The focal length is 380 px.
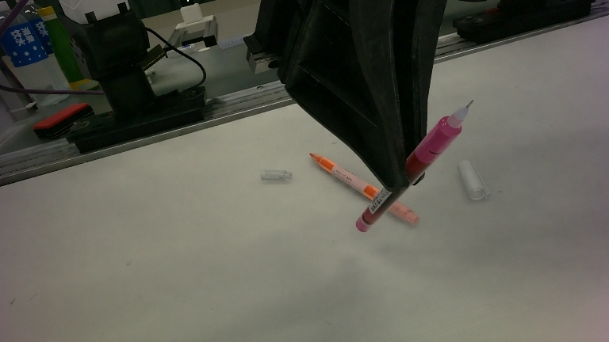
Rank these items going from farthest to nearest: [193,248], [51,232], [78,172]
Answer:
[78,172] > [51,232] > [193,248]

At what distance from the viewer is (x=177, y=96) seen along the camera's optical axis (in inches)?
22.50

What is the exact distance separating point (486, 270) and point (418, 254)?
41 millimetres

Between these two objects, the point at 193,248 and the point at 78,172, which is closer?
the point at 193,248

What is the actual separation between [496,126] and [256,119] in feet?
0.951

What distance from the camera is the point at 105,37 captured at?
1.489 feet

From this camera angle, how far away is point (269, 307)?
23.9 centimetres

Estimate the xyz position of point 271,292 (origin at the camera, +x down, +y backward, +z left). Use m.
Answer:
(0.081, -0.249, 0.022)

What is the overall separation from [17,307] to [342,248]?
254mm

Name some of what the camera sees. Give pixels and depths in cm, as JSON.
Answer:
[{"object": "clear cap", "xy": [469, 176], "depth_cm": 28.8}, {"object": "orange pen", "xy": [354, 180], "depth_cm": 31.9}, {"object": "clear box", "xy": [238, 40], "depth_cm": 91.0}]

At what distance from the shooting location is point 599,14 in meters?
0.569

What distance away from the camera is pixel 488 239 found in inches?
9.77

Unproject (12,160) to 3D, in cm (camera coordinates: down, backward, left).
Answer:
(-1.6, -57.2, 44.4)

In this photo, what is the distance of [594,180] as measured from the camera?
0.896 ft

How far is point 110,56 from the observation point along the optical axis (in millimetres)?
470

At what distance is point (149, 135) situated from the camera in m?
0.538

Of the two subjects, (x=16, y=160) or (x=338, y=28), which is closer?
(x=338, y=28)

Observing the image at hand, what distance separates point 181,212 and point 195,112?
0.747 feet
